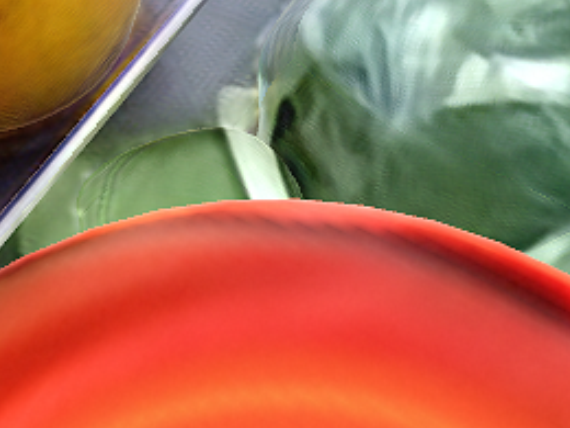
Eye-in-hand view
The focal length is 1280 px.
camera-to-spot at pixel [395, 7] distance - 39.8 centimeters.
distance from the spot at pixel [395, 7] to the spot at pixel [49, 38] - 10.8 centimeters.
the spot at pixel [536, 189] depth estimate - 36.1 centimeters.
